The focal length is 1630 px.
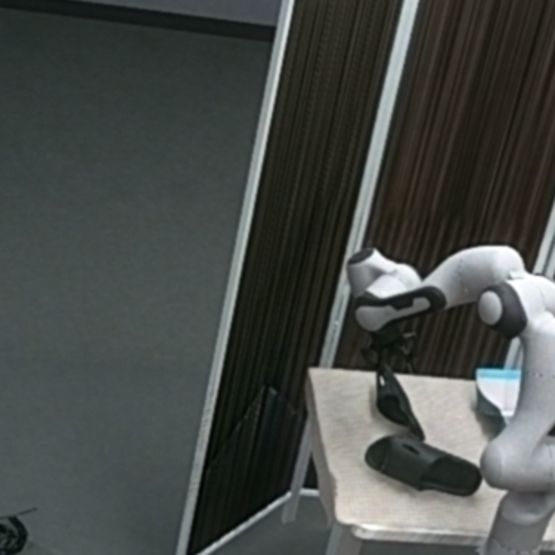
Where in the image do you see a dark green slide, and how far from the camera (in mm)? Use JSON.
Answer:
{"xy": [418, 459], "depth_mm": 3680}

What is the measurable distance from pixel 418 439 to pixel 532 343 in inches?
25.70

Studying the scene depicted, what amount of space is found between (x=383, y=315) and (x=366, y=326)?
0.06 m

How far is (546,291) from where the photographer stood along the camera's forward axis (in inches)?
130.27

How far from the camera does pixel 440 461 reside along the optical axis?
146.40 inches

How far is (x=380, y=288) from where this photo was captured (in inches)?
140.95

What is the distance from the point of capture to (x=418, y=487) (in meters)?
3.73

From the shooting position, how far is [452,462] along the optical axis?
3.72m

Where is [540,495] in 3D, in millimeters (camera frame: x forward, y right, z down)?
(3332, 543, 449)

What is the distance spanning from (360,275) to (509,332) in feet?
1.60

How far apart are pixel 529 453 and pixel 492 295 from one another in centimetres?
32.5

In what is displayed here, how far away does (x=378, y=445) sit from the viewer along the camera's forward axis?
372.4 centimetres

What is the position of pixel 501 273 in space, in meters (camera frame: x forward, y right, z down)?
(3.341, 0.461, -0.008)

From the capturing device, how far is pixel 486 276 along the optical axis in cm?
335.7

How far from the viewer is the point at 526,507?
3.34 metres
